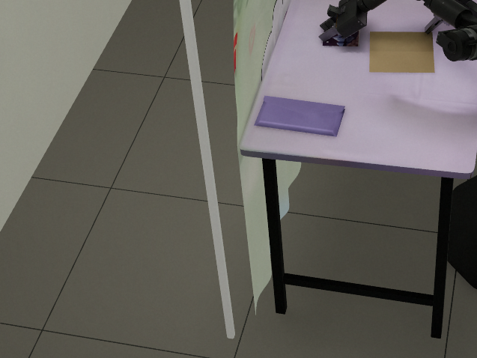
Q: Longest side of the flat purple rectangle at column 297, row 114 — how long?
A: It's 0.7ft long.
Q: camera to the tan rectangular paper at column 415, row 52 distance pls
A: Estimated at 9.6ft.
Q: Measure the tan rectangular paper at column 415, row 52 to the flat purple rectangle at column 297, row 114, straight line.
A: 1.4ft or so.
